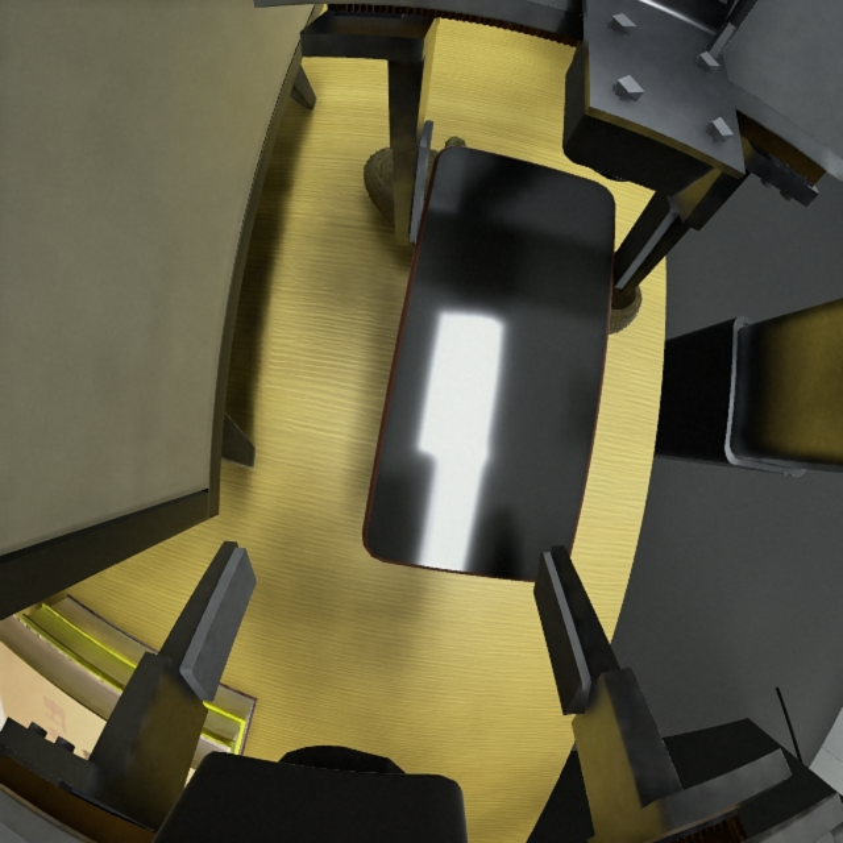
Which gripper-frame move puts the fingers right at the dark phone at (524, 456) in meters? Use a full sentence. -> It's 0.04 m to the right, 0.01 m up and 0.04 m forward.
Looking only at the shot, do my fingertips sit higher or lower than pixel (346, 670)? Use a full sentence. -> In the shot, the fingertips appear higher than pixel (346, 670).
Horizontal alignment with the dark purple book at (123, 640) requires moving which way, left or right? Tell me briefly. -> Looks like left.
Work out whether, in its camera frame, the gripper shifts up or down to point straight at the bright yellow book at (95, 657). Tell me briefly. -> Direction: down.
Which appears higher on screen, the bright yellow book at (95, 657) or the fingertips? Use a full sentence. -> In the picture, the fingertips appear higher than the bright yellow book at (95, 657).
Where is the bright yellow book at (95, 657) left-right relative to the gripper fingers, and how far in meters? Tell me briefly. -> From here, 0.30 m to the left.
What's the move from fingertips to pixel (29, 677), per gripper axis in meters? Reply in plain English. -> 0.34 m to the left, 0.21 m down and 0.01 m forward in the hand's frame.
